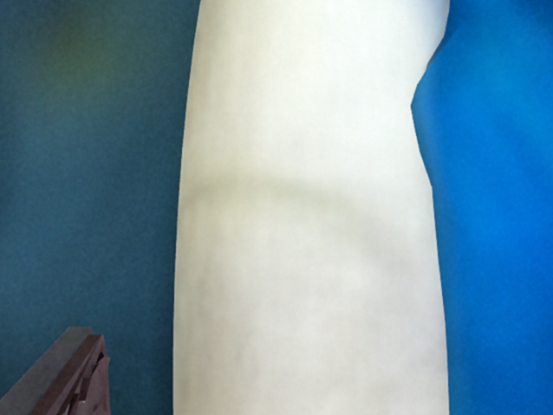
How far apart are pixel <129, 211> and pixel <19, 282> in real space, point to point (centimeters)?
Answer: approx. 3.0 cm
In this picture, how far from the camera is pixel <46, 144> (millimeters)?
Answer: approx. 161 mm
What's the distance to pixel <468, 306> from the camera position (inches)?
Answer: approx. 3.8 in
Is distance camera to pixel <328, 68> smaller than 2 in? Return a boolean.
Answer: false
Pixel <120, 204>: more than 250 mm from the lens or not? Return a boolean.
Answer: false
